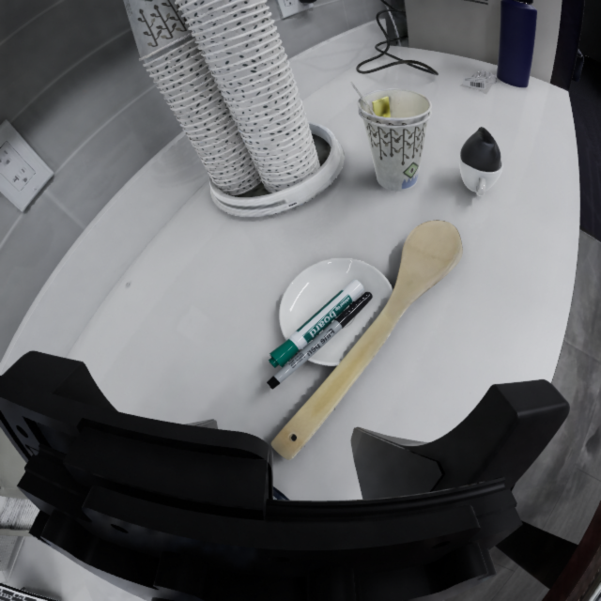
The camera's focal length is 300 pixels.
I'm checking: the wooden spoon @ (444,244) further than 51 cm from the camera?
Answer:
no
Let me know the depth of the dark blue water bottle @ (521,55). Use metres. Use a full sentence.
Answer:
The depth of the dark blue water bottle @ (521,55) is 0.38 m.
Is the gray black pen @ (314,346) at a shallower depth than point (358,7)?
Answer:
yes
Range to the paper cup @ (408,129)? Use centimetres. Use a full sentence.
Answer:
The paper cup @ (408,129) is at a depth of 28 cm.
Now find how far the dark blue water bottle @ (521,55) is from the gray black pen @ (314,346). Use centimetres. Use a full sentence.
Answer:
The 3D distance between the gray black pen @ (314,346) and the dark blue water bottle @ (521,55) comes to 81 cm.
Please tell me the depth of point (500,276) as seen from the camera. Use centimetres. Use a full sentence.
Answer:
Point (500,276) has a depth from the camera of 28 cm.
